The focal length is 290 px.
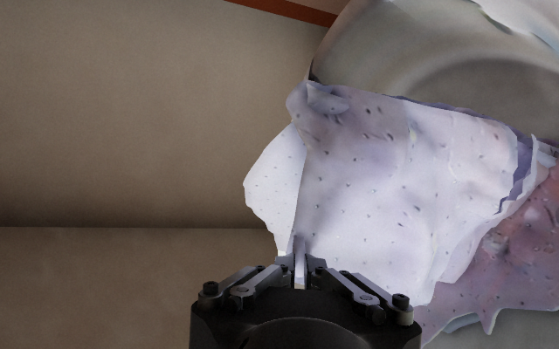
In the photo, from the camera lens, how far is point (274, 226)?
1.163 ft

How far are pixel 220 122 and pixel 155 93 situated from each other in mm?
238

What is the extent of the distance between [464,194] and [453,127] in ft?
0.168

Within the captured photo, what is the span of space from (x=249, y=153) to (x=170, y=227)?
442 millimetres

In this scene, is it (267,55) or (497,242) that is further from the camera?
(267,55)

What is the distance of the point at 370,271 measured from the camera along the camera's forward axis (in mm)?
235

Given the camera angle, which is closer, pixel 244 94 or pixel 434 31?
pixel 434 31

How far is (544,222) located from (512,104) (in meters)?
0.138

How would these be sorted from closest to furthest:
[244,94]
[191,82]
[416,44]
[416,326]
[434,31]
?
[416,326] < [434,31] < [416,44] < [191,82] < [244,94]

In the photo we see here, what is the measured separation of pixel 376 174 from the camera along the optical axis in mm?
211

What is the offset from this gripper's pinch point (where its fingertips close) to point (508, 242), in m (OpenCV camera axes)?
(0.202, -0.001, 0.042)

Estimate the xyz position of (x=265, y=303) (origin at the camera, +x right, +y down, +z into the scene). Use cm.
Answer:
(-0.6, 5.6, 12.5)

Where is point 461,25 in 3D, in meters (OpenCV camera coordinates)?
(0.186, -0.152, 0.296)

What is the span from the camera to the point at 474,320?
0.326 meters

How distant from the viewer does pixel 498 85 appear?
334 mm

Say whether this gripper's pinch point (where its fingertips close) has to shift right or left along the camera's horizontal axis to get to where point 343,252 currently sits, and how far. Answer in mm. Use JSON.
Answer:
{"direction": "right", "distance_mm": 36}

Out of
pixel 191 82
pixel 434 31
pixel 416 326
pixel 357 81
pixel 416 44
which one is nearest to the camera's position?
pixel 416 326

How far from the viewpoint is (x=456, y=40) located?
13.03 inches

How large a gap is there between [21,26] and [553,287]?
4.104ft

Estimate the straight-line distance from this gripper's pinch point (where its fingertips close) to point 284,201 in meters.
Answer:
0.095

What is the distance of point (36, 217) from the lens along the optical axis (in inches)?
40.49

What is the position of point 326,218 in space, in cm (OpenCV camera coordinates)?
(3.7, 3.4, 22.6)

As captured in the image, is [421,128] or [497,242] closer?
[421,128]

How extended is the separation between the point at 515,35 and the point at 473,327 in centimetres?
31.2

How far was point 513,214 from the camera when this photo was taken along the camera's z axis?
0.869 feet

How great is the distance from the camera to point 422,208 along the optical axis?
0.202 meters

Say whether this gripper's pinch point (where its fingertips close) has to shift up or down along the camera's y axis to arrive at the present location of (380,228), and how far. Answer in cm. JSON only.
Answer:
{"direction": "up", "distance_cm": 2.4}
